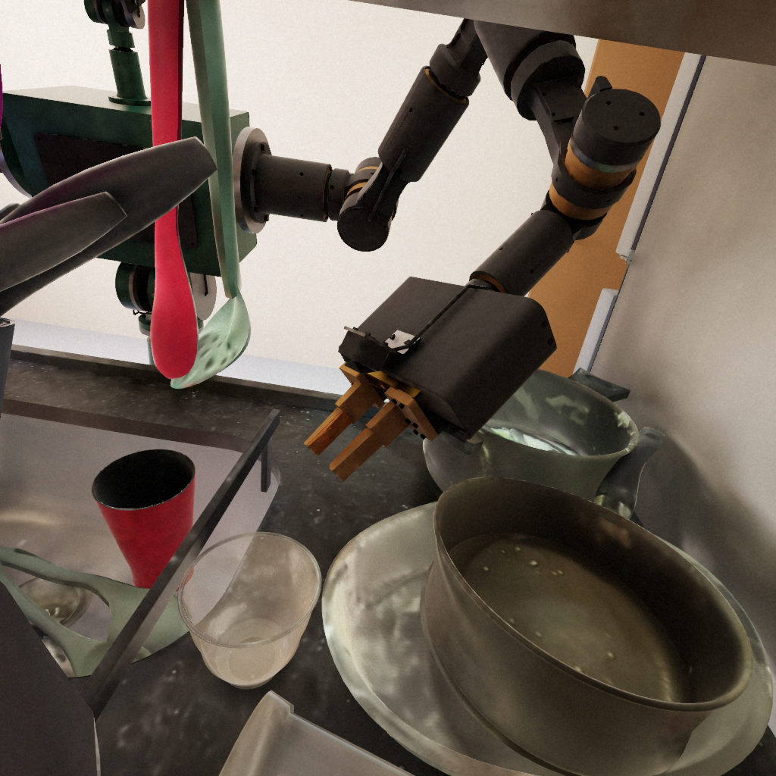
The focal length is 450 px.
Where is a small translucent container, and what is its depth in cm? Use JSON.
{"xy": [260, 611], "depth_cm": 30.3}
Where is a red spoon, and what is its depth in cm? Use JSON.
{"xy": [175, 354], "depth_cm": 27.1}
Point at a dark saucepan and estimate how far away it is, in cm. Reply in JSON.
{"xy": [582, 618], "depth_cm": 30.0}
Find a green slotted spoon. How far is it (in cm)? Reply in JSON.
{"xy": [205, 21], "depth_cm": 20.6}
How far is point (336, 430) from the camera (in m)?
0.325
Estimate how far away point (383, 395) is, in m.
0.343
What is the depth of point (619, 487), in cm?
36.1
